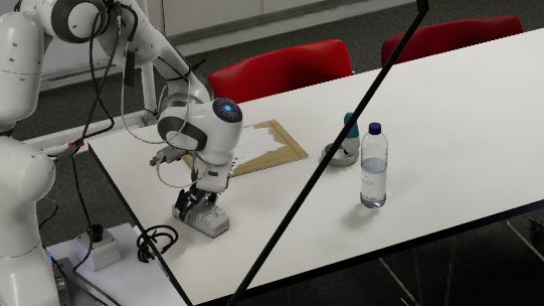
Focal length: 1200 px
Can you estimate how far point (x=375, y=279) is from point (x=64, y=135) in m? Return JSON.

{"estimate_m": 1.13}

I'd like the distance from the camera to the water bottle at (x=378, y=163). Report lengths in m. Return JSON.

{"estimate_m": 2.76}

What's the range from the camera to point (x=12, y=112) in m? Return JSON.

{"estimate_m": 2.29}

